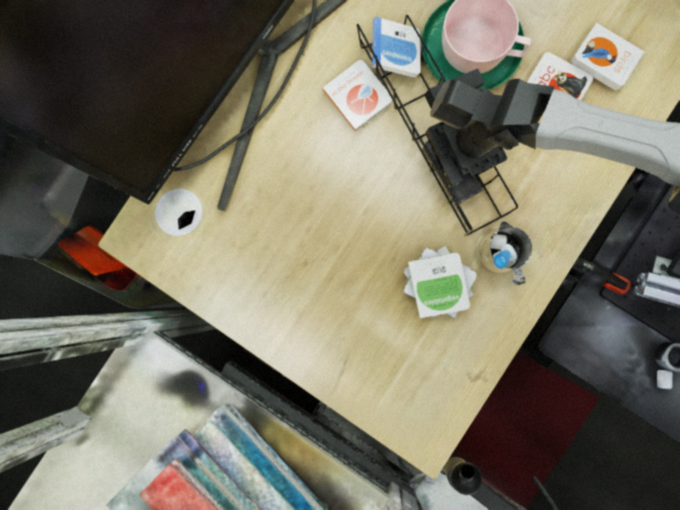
- Estimate the camera's range to the white board book at (362, 90). Report lengths in millimeters.
- 1036 millimetres.
- So how far away from us is the black wire rack at (414, 139) in this picture? Report lengths in millimeters.
- 986 millimetres.
- From where this photo was taken, how far away is the pink cup at (480, 27)? Report lengths in millimeters.
- 1037 millimetres.
- What's the spatial distance between the point at (100, 55) and the black wire rack at (414, 139)? Report lengths in millimeters.
- 513 millimetres.
- Taking depth into account, what's the distance between the point at (606, 355) and the pink cup at (480, 27)? Report lengths in millimeters.
- 646 millimetres.
- How far back from the point at (100, 55) is the point at (11, 489) along the optical axis? Report lengths in millimeters.
- 1043 millimetres.
- Camera-wise, the point at (96, 69) or the point at (583, 293), which is closer?
- The point at (96, 69).
- Measure the white board book at (362, 90) to the point at (11, 489), straight line. Report lengths in millimeters.
- 1681 millimetres.
